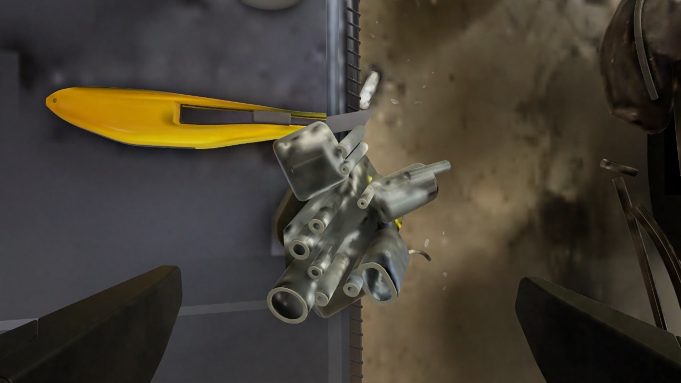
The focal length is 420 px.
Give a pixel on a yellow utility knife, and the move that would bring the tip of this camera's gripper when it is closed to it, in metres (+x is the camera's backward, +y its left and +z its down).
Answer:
(104, 106), offset (-0.073, 0.105, -0.062)

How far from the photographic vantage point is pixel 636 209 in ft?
0.870

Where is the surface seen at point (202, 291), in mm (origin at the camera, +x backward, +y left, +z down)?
(-206, 67, 49)

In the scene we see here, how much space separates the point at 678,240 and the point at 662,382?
481 mm

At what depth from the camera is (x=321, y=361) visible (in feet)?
0.723

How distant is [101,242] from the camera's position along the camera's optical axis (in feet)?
0.641

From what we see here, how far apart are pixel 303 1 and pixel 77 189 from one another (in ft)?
0.468

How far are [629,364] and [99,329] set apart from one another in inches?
3.60

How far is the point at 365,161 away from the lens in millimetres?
189

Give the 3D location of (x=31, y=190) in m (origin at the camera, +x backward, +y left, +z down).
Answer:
(-0.189, 0.138, -0.001)

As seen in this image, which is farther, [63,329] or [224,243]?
[224,243]

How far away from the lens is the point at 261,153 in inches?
8.39

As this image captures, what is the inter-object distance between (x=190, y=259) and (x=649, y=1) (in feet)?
1.083

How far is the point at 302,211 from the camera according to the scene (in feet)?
0.549

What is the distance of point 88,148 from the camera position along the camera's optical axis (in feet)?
0.637

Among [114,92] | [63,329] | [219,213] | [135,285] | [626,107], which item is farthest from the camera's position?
[626,107]

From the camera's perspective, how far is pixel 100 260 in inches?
7.69
